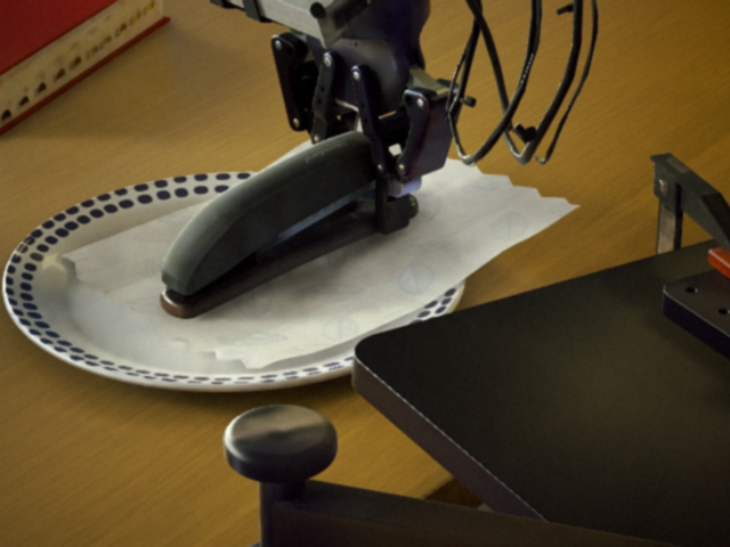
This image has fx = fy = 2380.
I'd like the distance from the camera to the surface at (445, 278). I need it in m.
1.35

how far is the surface at (638, 527) from the black stapler located at (269, 217) in real life
I need it in m.
0.41

the black stapler located at (269, 217) or the surface at (672, 321) nearer to camera
surface at (672, 321)

What distance separates the surface at (91, 445) from the surface at (420, 452)? I need it in m.
0.17

Give me the direct distance from the surface at (672, 321) to the surface at (445, 278). I need it in m.
0.22

